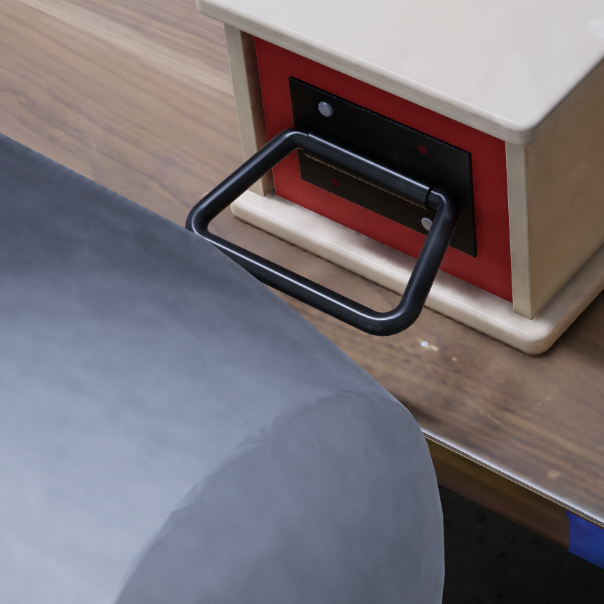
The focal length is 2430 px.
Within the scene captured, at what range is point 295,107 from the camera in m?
0.906

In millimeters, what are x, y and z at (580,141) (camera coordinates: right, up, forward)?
(99, 57, 867)

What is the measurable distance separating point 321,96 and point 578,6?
10.1cm

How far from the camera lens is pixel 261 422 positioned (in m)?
0.348

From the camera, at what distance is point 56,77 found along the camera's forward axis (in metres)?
1.034

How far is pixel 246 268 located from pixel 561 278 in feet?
0.388

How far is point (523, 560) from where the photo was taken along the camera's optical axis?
6.331ft

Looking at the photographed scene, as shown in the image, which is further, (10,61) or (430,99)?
(10,61)

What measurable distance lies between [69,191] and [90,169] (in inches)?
23.87

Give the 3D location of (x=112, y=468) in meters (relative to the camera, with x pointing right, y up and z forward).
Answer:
(-0.027, -0.023, 0.341)

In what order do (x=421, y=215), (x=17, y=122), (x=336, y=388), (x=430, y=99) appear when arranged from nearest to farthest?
(x=336, y=388)
(x=430, y=99)
(x=421, y=215)
(x=17, y=122)

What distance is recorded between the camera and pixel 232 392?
1.150 ft

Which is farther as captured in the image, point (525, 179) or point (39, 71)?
point (39, 71)

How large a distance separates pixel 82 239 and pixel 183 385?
1.33 inches

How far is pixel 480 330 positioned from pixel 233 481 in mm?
566

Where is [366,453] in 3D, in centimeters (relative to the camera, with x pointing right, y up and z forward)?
(1.0, -2.2, 36.0)

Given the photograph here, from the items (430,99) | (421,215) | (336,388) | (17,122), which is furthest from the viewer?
(17,122)

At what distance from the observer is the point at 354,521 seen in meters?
0.354

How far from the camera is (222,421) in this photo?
346 millimetres

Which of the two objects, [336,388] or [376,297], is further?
[376,297]

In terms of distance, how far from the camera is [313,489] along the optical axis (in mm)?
349

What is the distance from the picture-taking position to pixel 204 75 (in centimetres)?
102.6

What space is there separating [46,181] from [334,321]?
530 millimetres
